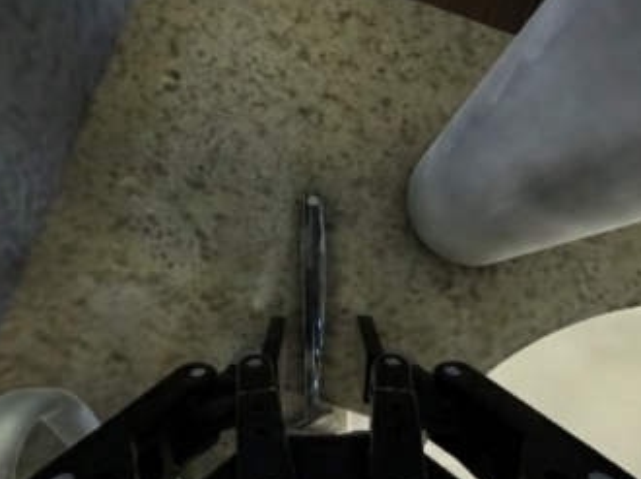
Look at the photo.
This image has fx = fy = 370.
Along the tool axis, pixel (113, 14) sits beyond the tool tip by eight centimetres.
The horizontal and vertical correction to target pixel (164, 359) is eight centimetres left and two centimetres down.
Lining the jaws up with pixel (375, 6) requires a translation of three centimetres right and sixteen centimetres up.
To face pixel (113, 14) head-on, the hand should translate eleven centimetres left and fifteen centimetres up.
